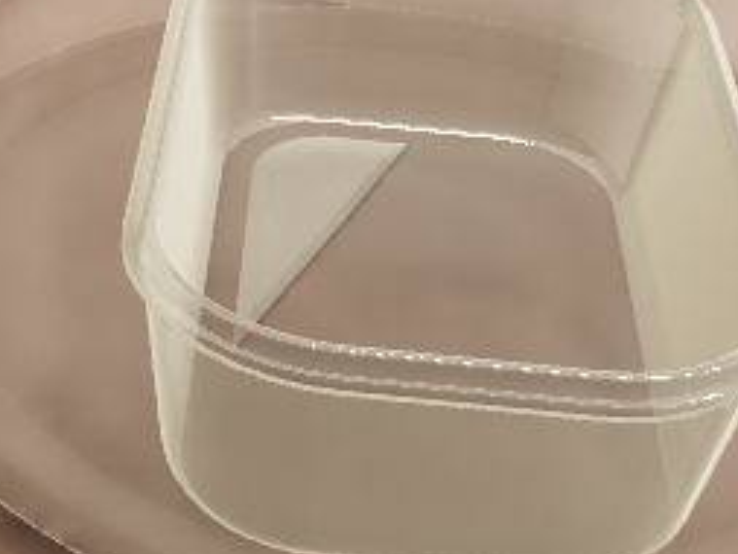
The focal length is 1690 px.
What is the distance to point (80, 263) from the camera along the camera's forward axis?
0.41 meters

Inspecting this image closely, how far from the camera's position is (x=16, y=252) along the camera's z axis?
411 mm

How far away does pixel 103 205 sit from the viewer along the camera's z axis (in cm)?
43.2

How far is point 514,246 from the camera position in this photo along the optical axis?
1.438 feet

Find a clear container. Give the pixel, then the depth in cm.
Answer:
(354, 479), 31.6 cm

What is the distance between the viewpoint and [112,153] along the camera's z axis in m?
0.45

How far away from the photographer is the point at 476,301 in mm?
416
